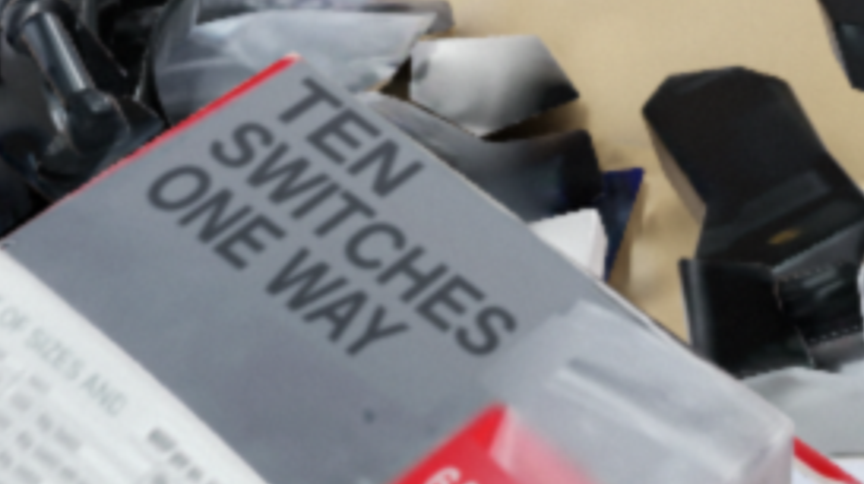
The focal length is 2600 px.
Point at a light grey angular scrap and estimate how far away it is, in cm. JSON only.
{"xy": [463, 83], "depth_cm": 58.8}
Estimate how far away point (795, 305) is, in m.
0.475
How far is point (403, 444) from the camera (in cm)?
32.1
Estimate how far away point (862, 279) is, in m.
0.469
